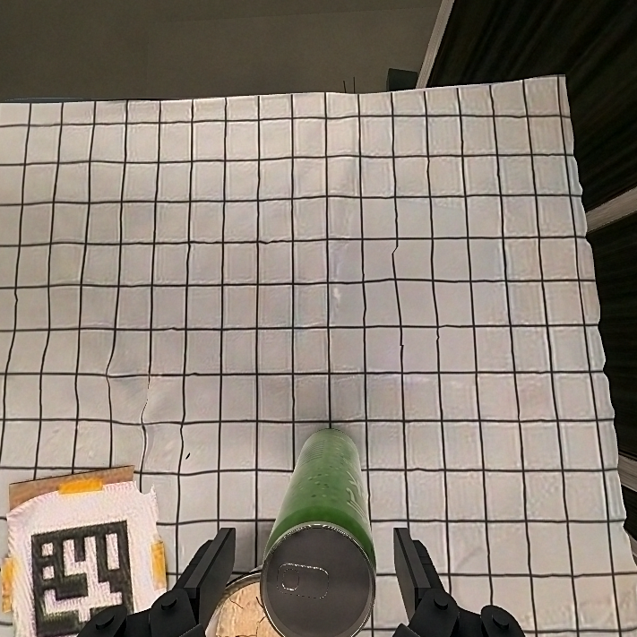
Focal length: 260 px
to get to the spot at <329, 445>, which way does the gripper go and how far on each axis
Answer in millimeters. 6 to the right, then 26 up, then 61 forward
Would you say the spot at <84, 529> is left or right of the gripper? left
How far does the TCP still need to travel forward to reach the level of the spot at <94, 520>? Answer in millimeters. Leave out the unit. 113
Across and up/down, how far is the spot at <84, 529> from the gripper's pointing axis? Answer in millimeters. 232 to the left, then 71 down
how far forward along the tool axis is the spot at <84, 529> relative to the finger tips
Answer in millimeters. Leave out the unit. 113
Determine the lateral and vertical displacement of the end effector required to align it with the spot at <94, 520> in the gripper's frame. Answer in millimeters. 223 to the left, then 63 down
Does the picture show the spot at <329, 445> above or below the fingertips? above
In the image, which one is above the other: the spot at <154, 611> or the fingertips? the fingertips
